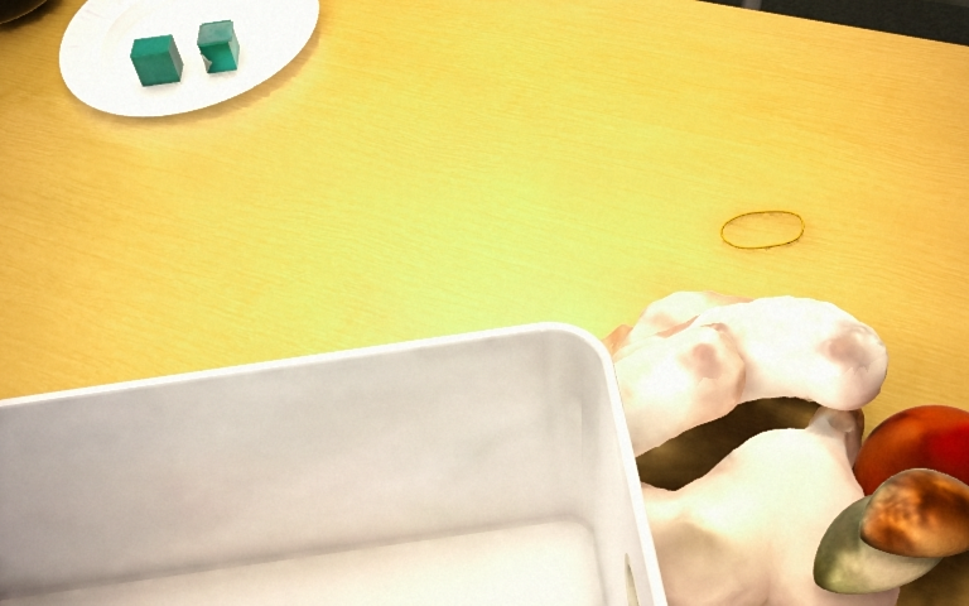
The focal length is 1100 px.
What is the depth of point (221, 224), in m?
0.808
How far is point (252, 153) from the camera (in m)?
0.858
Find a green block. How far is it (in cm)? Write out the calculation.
Pixel: (148, 59)
Edges: (132, 64), (181, 57)
Size in pixels = √((181 − 132)² + (64 − 57)²) = 49 px
Real size ≈ 4.1 cm
Distance = focal length × real size / size in pixels = 1100 × 4.1 / 49 = 92.0 cm
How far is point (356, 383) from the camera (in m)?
0.512
